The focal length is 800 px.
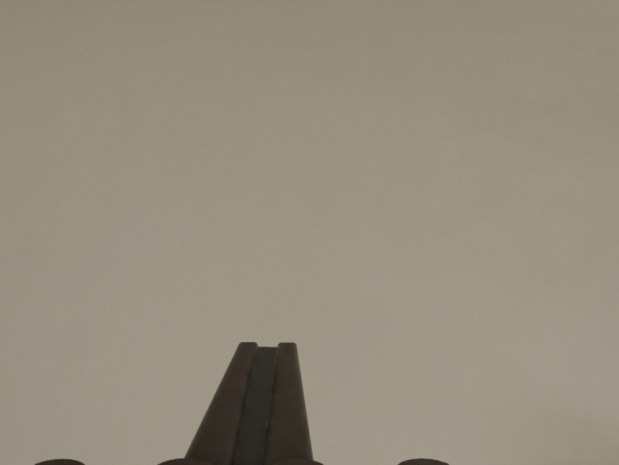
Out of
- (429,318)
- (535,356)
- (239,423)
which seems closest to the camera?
(239,423)

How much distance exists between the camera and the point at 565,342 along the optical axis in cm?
81.2

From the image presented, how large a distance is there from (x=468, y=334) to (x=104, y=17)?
85.0 centimetres

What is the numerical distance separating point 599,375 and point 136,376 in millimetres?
491

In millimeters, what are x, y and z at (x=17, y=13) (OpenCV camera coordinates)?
(-510, -382, 1407)

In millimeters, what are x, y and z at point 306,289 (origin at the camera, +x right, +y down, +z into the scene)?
(-3, 65, 921)

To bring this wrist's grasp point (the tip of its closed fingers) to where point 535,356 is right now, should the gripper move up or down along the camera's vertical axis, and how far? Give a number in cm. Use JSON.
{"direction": "down", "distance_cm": 8.8}

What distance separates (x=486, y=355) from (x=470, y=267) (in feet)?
0.365

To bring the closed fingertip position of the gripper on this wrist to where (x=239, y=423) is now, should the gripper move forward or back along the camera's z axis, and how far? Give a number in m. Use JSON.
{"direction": "back", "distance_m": 0.042}

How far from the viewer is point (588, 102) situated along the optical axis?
99.8 cm

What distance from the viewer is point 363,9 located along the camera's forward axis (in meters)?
1.204

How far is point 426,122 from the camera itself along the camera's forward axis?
1038 mm

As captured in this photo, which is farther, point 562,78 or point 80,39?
point 80,39

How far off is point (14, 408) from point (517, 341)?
56.1 centimetres

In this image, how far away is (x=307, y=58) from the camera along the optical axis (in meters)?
1.165

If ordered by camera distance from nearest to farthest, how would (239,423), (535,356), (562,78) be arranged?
(239,423) → (535,356) → (562,78)

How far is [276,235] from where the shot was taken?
3.214 ft

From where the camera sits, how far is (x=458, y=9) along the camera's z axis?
1.157m

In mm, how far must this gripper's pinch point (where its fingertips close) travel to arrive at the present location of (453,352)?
666

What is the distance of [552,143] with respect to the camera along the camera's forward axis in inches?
38.23

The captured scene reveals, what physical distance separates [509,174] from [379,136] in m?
0.179

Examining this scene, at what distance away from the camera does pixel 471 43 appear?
1.109m

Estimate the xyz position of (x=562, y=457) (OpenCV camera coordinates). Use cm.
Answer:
(23.4, 20.9, 74.5)

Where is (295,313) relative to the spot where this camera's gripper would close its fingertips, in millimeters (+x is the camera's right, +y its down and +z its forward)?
(-5, 54, 712)

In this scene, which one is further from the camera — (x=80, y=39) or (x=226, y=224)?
(x=80, y=39)

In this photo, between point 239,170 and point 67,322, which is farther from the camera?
point 239,170

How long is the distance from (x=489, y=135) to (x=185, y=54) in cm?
49.8
